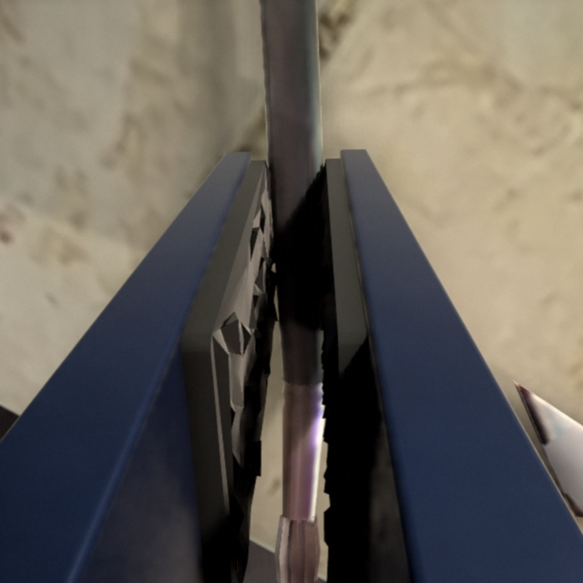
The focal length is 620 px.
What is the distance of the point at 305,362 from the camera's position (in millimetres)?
92

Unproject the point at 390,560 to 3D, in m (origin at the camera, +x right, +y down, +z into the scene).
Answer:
(0.005, 0.013, 0.029)

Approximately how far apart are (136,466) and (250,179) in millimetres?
50

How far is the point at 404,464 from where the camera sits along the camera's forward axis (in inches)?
1.08

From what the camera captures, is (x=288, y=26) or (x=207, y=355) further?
(x=288, y=26)

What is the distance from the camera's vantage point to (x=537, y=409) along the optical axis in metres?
0.110

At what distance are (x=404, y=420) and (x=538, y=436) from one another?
0.306 ft

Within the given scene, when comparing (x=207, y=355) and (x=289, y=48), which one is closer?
(x=207, y=355)

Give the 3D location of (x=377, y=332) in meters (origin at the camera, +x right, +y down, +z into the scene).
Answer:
(0.005, 0.003, 0.038)

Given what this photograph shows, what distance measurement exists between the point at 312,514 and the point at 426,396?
8.2 cm

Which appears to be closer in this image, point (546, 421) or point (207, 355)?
point (207, 355)

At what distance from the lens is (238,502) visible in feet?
0.158

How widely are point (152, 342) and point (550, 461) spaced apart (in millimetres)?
99

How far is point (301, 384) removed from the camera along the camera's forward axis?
94 mm

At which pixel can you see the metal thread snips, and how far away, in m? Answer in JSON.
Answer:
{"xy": [558, 449], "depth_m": 0.113}

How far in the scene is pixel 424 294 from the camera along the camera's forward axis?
0.141ft

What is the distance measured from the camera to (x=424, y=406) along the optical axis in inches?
1.23

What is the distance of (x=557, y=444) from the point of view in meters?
0.113
